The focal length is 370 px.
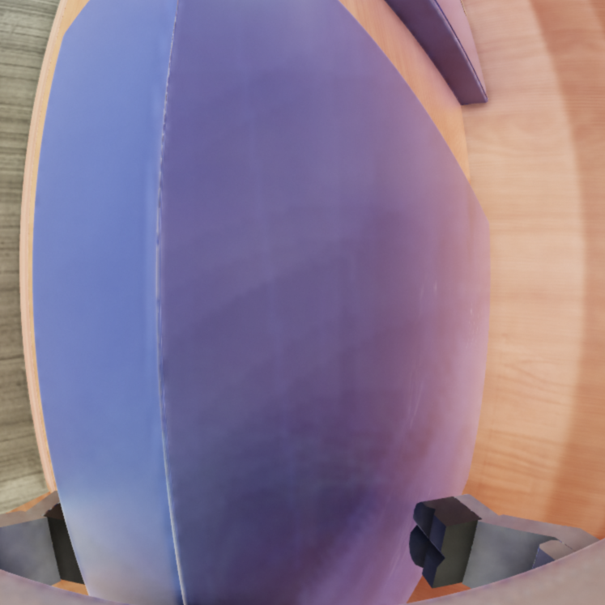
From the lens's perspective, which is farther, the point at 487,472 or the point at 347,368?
the point at 487,472

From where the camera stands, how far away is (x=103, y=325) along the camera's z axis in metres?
0.034

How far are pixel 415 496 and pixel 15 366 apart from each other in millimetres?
536

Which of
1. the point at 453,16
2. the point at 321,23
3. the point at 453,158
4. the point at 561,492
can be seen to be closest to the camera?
the point at 321,23

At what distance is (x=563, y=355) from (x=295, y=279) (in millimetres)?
434

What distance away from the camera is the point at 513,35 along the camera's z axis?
34.3 centimetres

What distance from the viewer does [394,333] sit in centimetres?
7.7

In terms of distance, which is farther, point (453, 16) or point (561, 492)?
point (561, 492)

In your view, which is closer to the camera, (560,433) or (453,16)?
(453,16)

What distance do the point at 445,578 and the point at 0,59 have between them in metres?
0.711

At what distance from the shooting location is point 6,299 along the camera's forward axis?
0.394 m

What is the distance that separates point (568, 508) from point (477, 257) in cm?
38.3

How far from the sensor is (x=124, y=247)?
0.032 meters

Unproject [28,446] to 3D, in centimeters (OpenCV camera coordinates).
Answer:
(-40.8, 21.3, 41.0)

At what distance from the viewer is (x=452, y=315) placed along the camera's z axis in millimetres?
135

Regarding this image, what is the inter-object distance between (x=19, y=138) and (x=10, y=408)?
15.94 inches

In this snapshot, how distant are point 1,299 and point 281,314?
1.765ft

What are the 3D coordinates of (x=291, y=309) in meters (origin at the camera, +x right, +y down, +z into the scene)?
(-0.001, 0.001, 0.045)

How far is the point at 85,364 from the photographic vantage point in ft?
0.122

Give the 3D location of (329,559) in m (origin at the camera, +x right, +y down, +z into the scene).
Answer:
(0.007, 0.050, 0.060)

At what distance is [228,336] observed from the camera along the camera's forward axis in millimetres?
36

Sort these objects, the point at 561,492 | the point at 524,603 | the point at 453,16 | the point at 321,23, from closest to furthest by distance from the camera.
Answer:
the point at 524,603 → the point at 321,23 → the point at 453,16 → the point at 561,492

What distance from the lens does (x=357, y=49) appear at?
0.211 feet
